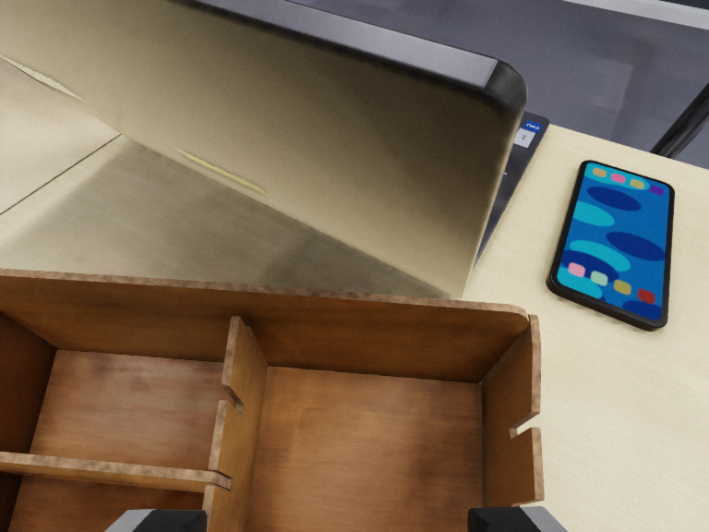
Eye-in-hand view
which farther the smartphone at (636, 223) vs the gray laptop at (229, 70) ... smartphone
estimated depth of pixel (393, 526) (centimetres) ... 16
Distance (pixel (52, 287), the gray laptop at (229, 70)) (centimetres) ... 10
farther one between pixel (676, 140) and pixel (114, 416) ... pixel (676, 140)
